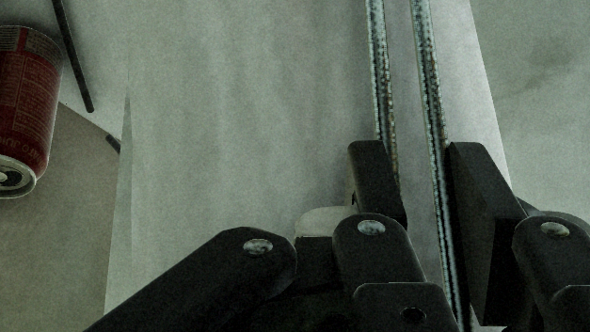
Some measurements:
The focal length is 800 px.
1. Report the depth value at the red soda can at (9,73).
568 millimetres
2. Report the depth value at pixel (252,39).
197 millimetres
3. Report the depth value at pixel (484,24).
392 millimetres
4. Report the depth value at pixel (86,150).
699 millimetres
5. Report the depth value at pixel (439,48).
212 millimetres
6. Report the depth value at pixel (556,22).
368 millimetres
